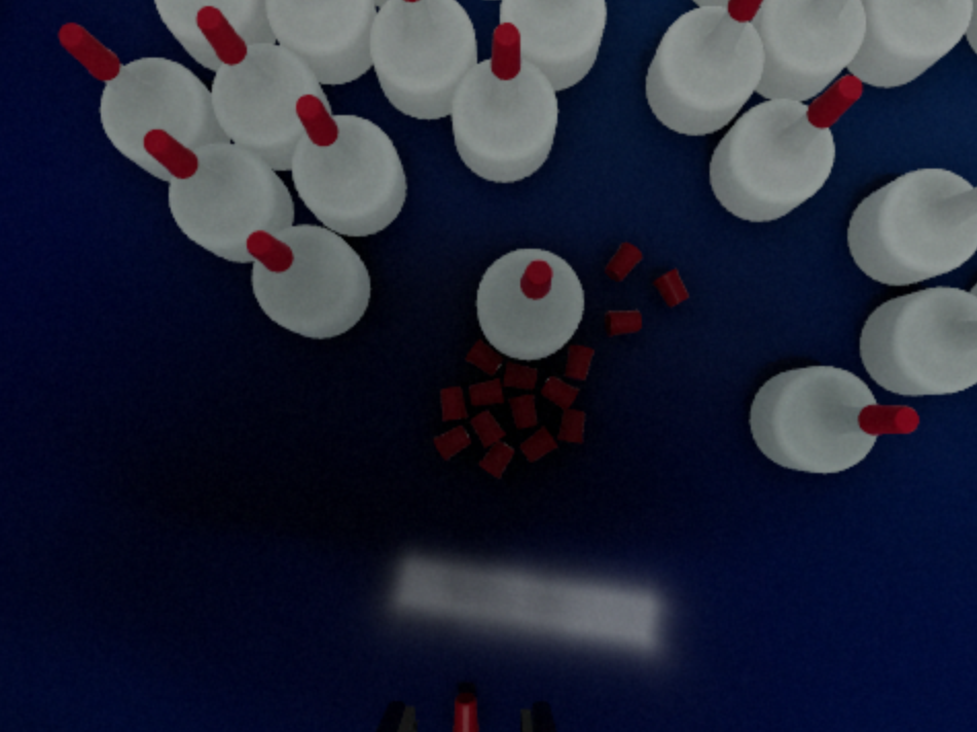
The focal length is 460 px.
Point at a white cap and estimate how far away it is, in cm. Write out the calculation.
Position in the image: (443, 52)
Endpoints: (372, 58), (476, 58)
Size in the image = 476 - 372 = 104 px
Real size: about 3.2 cm
Distance from the camera = focal length * real size / size in the image = 460 * 3.2 / 104 = 14.2 cm
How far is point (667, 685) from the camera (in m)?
0.150
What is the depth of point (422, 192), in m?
0.153
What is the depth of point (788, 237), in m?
0.153
